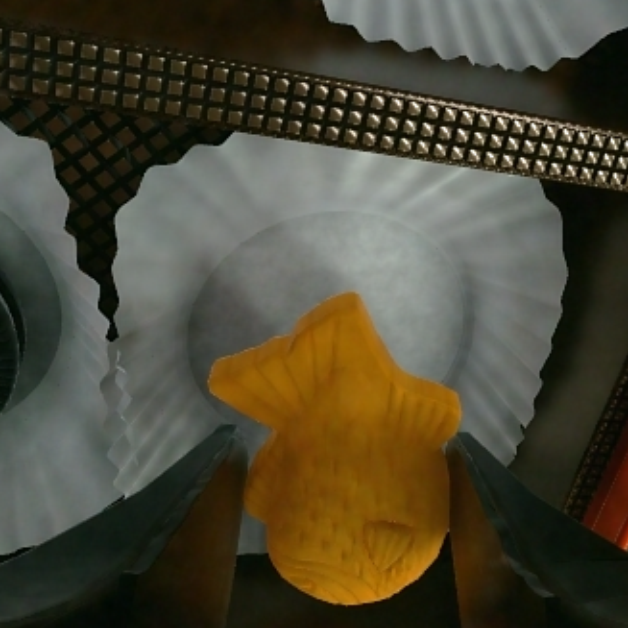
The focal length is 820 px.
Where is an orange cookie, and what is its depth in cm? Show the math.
Position in the image: (383, 452)
Opposite edges: (244, 506), (458, 395)
Size in the image = sqrt((458 - 244)^2 + (506 - 395)^2) = 241 px
Real size: about 4.2 cm
Depth = focal length * real size / size in the image = 820 * 4.2 / 241 = 14.3 cm
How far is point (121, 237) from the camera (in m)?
0.14
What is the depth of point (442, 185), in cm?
14.9
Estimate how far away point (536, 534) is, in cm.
9.4
